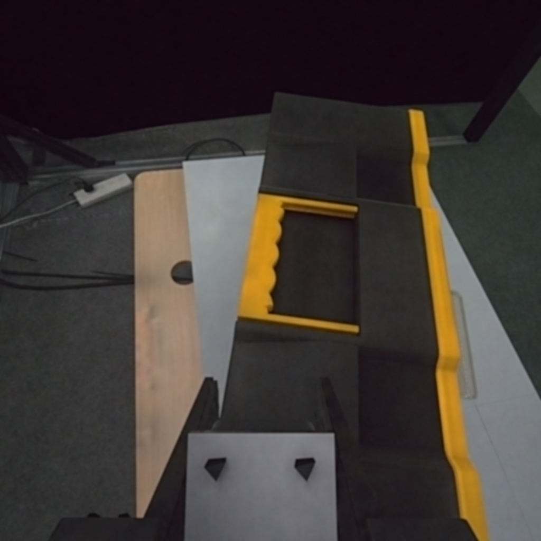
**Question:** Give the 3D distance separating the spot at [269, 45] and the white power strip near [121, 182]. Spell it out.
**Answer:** three feet

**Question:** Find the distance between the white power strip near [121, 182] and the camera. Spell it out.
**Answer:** five feet

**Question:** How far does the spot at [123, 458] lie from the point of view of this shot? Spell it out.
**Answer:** three feet

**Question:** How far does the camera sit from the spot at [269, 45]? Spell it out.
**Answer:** five feet

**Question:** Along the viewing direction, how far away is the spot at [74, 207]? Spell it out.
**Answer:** five feet

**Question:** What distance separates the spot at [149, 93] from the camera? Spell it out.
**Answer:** five feet

